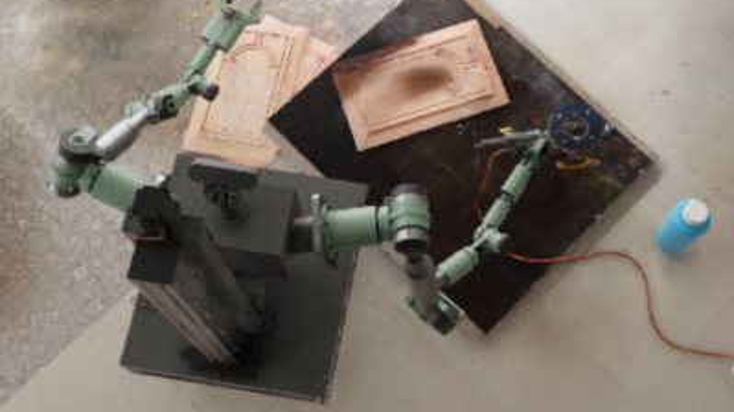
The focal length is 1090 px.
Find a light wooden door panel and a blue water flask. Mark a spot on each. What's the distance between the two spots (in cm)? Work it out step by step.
Light wooden door panel: pixel (385, 109), depth ≈ 342.8 cm
Blue water flask: pixel (677, 238), depth ≈ 318.9 cm
Offset across the image ≈ 94.8 cm
Depth offset = 342.8 - 318.9 = 23.9 cm
Distance = √(offset across the image² + depth offset²) = √(94.8² + 23.9²) = 97.8 cm
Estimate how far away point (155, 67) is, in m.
3.769
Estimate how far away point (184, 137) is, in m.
3.655
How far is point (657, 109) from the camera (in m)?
3.530
